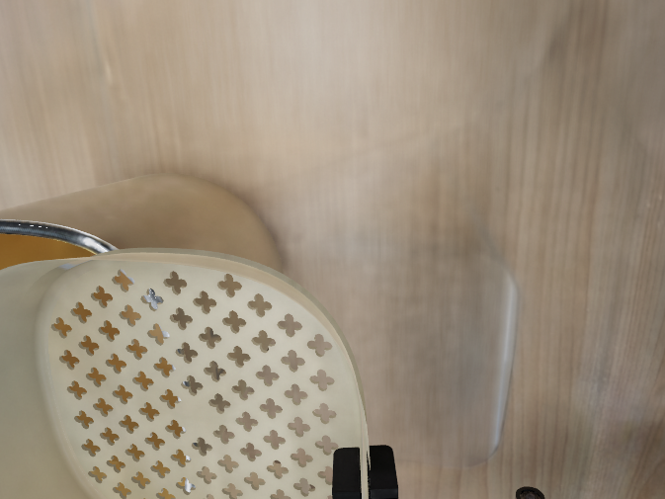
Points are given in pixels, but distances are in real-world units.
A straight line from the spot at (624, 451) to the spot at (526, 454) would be six centimetres long.
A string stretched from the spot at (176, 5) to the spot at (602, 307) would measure twenty-eight centimetres.
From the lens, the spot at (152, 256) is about sixteen centimetres away.
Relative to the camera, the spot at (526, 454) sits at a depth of thirty-three centimetres.
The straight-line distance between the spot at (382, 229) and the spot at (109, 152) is seventeen centimetres.
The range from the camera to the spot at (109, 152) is thirty-three centimetres.
